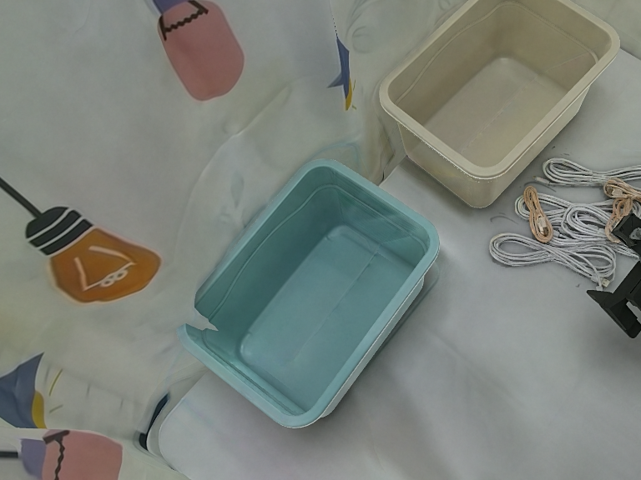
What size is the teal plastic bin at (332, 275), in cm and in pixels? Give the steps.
Real span ≈ 31.2 cm
Opposite edges: (236, 390), (382, 189)
Apparent span = √((382 − 236)² + (390 − 189)²) = 248 px
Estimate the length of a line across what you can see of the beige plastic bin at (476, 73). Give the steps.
Real span ≈ 24.3 cm
Opposite edges: (440, 26), (555, 134)
Apparent span = √((555 − 440)² + (134 − 26)²) = 158 px
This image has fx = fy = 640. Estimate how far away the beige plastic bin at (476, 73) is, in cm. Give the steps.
Distance = focal length × real span / apparent span = 640 × 24.3 / 158 = 98.4 cm
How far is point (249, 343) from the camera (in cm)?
94.9
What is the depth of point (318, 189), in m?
0.909
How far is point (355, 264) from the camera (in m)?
0.985
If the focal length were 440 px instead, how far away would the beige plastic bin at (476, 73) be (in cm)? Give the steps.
Distance = focal length × real span / apparent span = 440 × 24.3 / 158 = 67.7 cm
